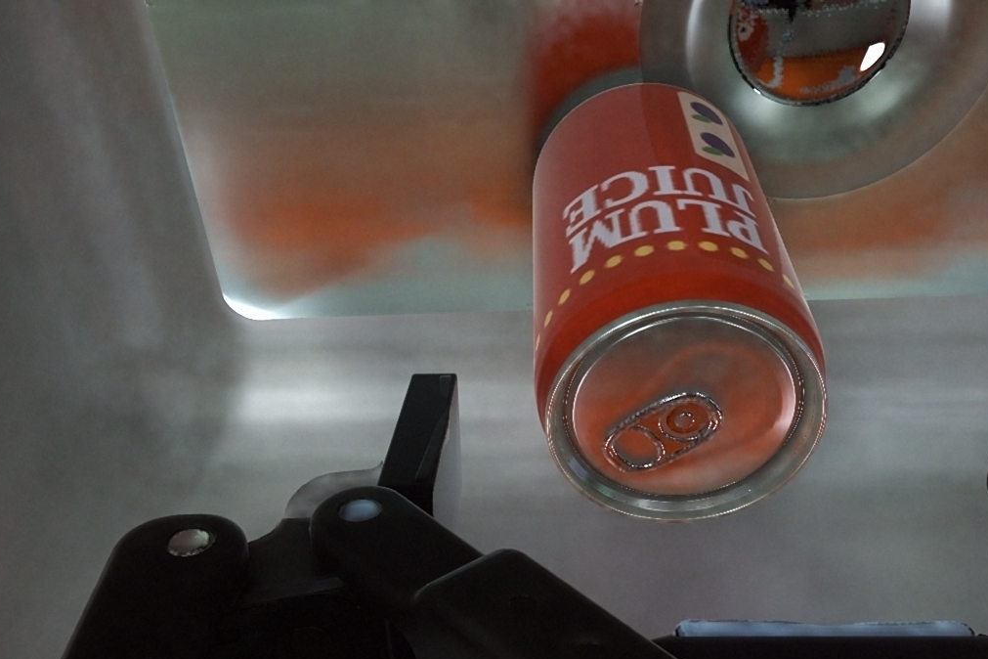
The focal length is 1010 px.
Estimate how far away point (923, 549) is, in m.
0.275
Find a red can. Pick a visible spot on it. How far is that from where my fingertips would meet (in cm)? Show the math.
Where the fingertips would meet: pixel (714, 390), depth ≈ 17.3 cm
Red can: pixel (650, 197), depth ≈ 20.2 cm
Forward = object depth - fingertip depth = 20.2 - 17.3 = 2.9 cm
Right of the fingertips ≈ -0.8 cm
Down from the fingertips ≈ -3.9 cm
Straight-line distance = √(forward² + right² + down²) = √(2.9² + (-0.8)² + (-3.9)²) = 4.9 cm
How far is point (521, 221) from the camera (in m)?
0.281
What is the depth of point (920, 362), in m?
0.302
